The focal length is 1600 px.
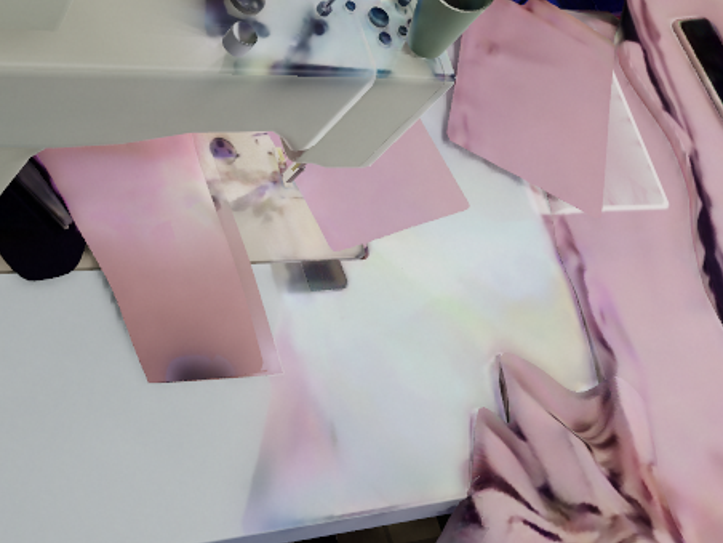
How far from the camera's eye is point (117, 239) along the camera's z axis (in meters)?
1.284

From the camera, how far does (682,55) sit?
1.791 meters

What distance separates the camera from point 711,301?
163.2 centimetres

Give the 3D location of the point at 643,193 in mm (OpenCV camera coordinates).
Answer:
(296, -83, 1664)

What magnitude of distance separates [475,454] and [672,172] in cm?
48.6

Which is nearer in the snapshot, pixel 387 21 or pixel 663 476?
pixel 387 21

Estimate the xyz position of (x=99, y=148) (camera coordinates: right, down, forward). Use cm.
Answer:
(-20.9, -9.9, 132.0)

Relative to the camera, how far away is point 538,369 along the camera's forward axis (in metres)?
1.462

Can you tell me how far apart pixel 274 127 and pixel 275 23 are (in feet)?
0.289

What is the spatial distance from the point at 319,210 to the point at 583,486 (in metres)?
0.334

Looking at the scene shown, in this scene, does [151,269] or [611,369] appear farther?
[611,369]

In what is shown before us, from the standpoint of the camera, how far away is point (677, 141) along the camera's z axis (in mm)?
1720

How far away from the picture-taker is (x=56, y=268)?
4.094ft

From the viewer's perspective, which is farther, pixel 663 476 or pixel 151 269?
pixel 663 476

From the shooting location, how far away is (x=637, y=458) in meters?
1.431

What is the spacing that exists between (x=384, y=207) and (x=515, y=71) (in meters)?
0.269

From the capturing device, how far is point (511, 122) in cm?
159.9

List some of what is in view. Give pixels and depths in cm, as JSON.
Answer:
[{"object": "black phone", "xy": [696, 36], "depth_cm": 180.9}]
